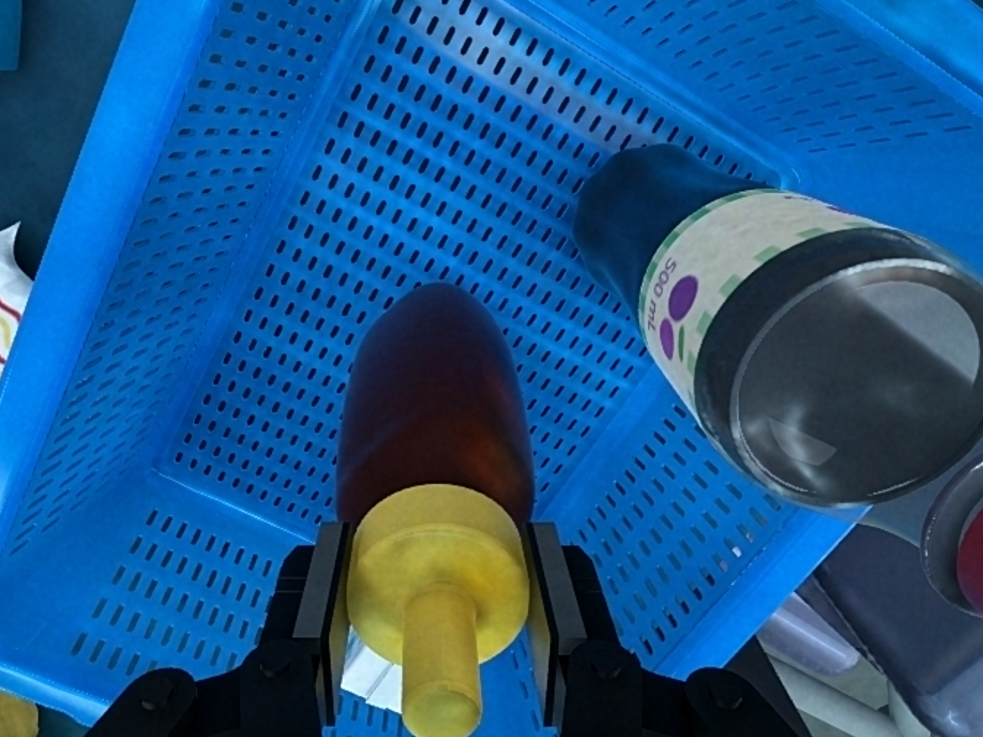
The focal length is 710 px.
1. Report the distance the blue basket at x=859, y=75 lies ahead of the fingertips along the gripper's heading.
I'd say 9.6 centimetres.
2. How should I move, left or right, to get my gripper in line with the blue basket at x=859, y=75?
right
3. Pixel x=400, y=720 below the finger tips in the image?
Yes.
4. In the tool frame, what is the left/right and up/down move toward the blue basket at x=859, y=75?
Go 12.6 centimetres right and 10.2 centimetres up.
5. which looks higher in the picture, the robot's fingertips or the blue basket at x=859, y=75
The blue basket at x=859, y=75 is higher in the picture.
